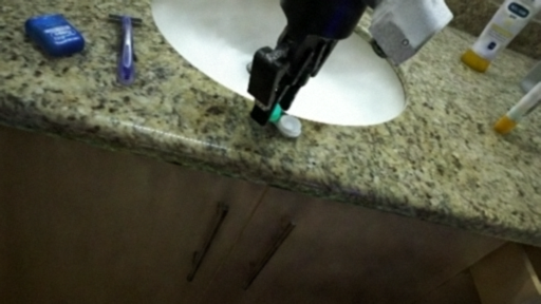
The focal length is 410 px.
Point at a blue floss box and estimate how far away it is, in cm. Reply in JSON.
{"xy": [61, 34], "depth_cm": 42.9}
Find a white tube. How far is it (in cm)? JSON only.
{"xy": [500, 32], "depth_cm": 76.4}
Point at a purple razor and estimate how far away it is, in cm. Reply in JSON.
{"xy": [127, 64], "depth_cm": 44.3}
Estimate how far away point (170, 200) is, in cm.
53.2
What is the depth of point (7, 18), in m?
0.442
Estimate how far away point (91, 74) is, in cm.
43.2
